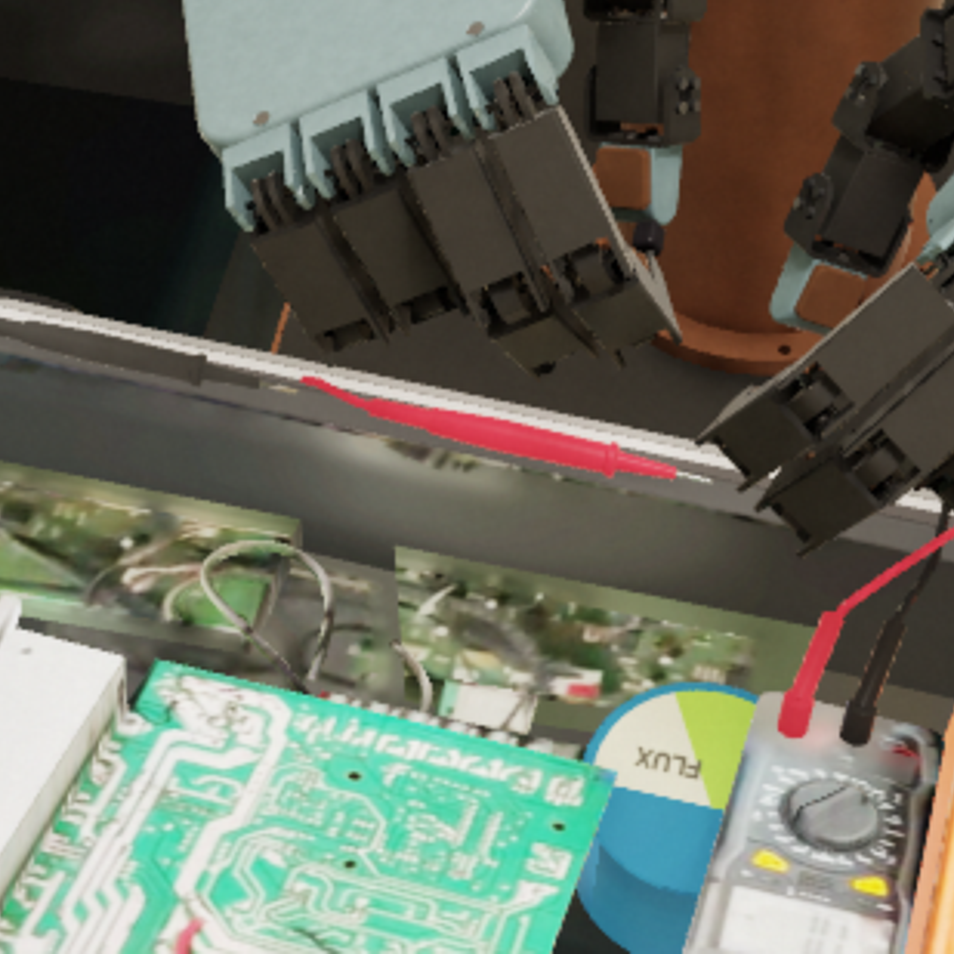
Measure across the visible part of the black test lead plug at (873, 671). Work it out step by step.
Physical size: about 4.3 cm
Edge pixels: (850, 743), (891, 617)
Apparent size = sqrt((891 - 850)^2 + (743 - 617)^2) = 133 px
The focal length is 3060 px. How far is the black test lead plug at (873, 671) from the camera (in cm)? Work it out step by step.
Distance = focal length * physical size / apparent size = 3060 * 4.3 / 133 = 98.9 cm
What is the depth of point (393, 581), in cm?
110.5
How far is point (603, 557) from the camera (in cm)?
106.6
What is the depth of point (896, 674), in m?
1.075
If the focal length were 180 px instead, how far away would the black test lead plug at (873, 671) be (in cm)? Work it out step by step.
Distance = focal length * physical size / apparent size = 180 * 4.3 / 133 = 5.8 cm
